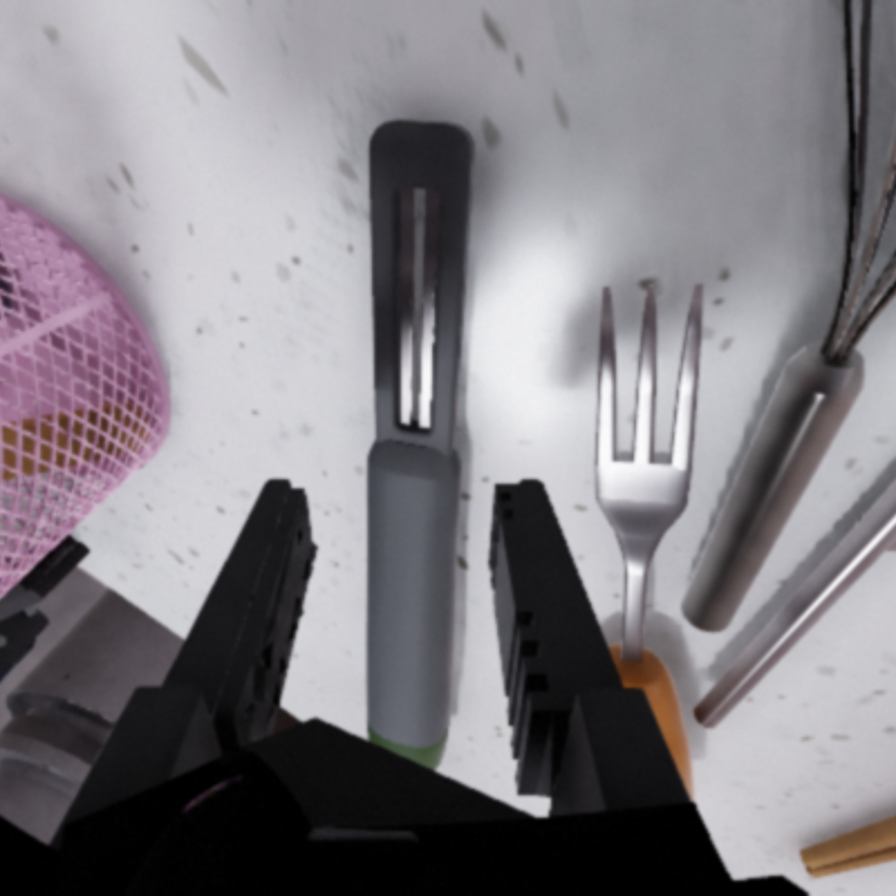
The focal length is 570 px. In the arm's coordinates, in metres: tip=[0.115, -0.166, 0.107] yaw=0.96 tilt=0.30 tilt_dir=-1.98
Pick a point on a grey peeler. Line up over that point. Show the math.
Grey peeler: at (404, 619)
Spot straight below the gripper: (449, 430)
Error right in the picture ≈ -0.008 m
Error up in the picture ≈ -0.052 m
Picture right, in the arm's axes = (cos(yaw), sin(yaw)) = (cos(0.96), sin(0.96)) = (0.574, 0.819)
Picture up, in the arm's axes = (-sin(yaw), cos(yaw)) = (-0.819, 0.574)
Move = error right × picture right + error up × picture up = -0.008 × (0.574, 0.819) + (-0.052) × (-0.819, 0.574) = (0.038, -0.036) m
Goal = tip + move = (0.115, -0.166) + (0.038, -0.036) = (0.153, -0.202) m
Distance to move = √(0.038² + (-0.036)²) = 0.052 m
Lined up already (within 0.02 m)? 0.052 ≥ 0.02, so no
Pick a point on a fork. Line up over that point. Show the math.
Fork: at (626, 491)
Spot straight below the gripper: (449, 430)
Error right in the picture ≈ 0.035 m
Error up in the picture ≈ -0.011 m
Picture right, in the arm's axes = (cos(yaw), sin(yaw)) = (cos(0.96), sin(0.96)) = (0.574, 0.819)
Picture up, in the arm's axes = (-sin(yaw), cos(yaw)) = (-0.819, 0.574)
Move = error right × picture right + error up × picture up = 0.035 × (0.574, 0.819) + (-0.011) × (-0.819, 0.574) = (0.029, 0.022) m
Goal = tip + move = (0.115, -0.166) + (0.029, 0.022) = (0.144, -0.144) m
Distance to move = √(0.029² + 0.022²) = 0.036 m
Lined up already (within 0.02 m)? 0.036 ≥ 0.02, so no
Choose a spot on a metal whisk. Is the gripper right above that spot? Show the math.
Metal whisk: at (722, 574)
Spot straight below the gripper: (449, 430)
Error right in the picture ≈ 0.054 m
Error up in the picture ≈ -0.020 m
Picture right, in the arm's axes = (cos(yaw), sin(yaw)) = (cos(0.96), sin(0.96)) = (0.574, 0.819)
Picture up, in the arm's axes = (-sin(yaw), cos(yaw)) = (-0.819, 0.574)
Move = error right × picture right + error up × picture up = 0.054 × (0.574, 0.819) + (-0.020) × (-0.819, 0.574) = (0.047, 0.033) m
Goal = tip + move = (0.115, -0.166) + (0.047, 0.033) = (0.162, -0.133) m
Distance to move = √(0.047² + 0.033²) = 0.057 m
Lined up (within 0.02 m)? 0.057 ≥ 0.02, so no
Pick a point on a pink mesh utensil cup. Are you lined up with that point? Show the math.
Pink mesh utensil cup: at (61, 316)
Spot straight below the gripper: (449, 430)
Error right in the picture ≈ -0.076 m
Error up in the picture ≈ 0.018 m
Picture right, in the arm's axes = (cos(yaw), sin(yaw)) = (cos(0.96), sin(0.96)) = (0.574, 0.819)
Picture up, in the arm's axes = (-sin(yaw), cos(yaw)) = (-0.819, 0.574)
Move = error right × picture right + error up × picture up = -0.076 × (0.574, 0.819) + 0.018 × (-0.819, 0.574) = (-0.058, -0.052) m
Goal = tip + move = (0.115, -0.166) + (-0.058, -0.052) = (0.057, -0.218) m
Distance to move = √((-0.058)² + (-0.052)²) = 0.078 m
Lined up (within 0.02 m)? 0.078 ≥ 0.02, so no
